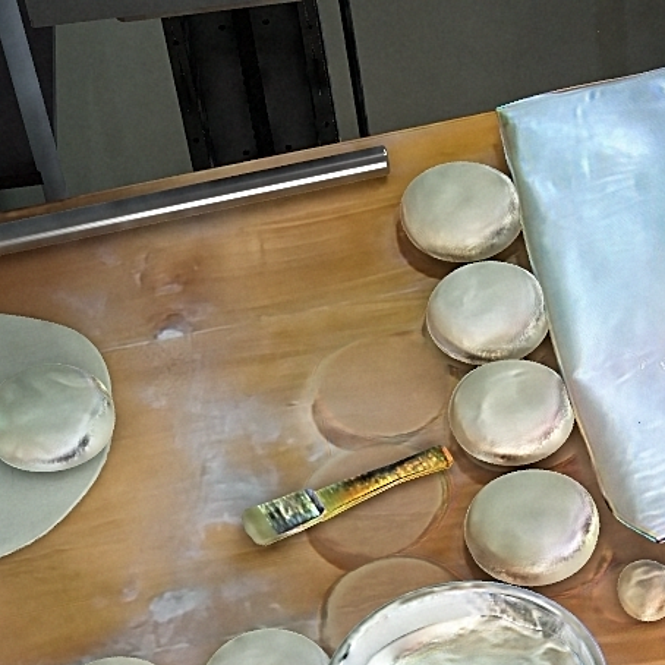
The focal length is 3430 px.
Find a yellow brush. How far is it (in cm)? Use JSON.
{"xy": [265, 516], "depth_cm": 261.3}
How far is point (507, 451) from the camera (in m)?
2.625
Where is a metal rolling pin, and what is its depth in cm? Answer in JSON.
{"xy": [224, 189], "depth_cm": 282.3}
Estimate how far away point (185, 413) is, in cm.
270.1
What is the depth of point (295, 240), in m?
2.812
